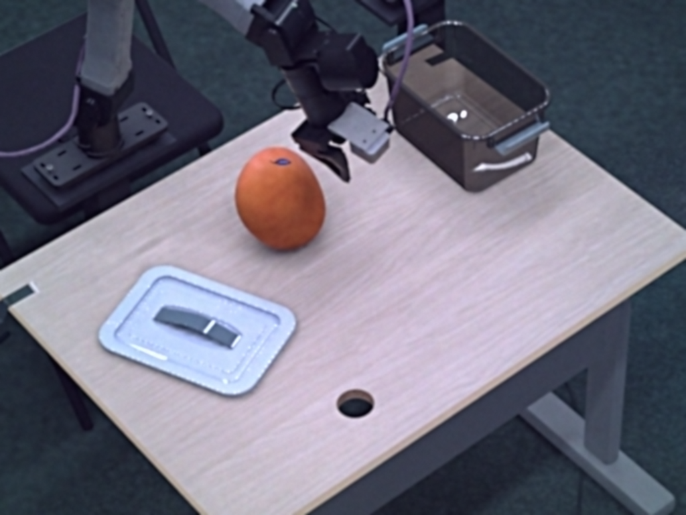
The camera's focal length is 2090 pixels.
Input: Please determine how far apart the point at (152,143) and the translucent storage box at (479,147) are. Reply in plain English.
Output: Looks like 0.51 metres.
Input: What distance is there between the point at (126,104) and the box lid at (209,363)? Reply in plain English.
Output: The distance is about 0.74 metres.
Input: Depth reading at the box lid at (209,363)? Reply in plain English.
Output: That's 2.79 metres.
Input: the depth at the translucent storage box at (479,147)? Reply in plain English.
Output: 2.91 metres from the camera.
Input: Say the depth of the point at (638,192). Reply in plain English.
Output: It's 3.82 metres away.
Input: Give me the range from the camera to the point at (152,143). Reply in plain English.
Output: 3.10 metres, roughly.
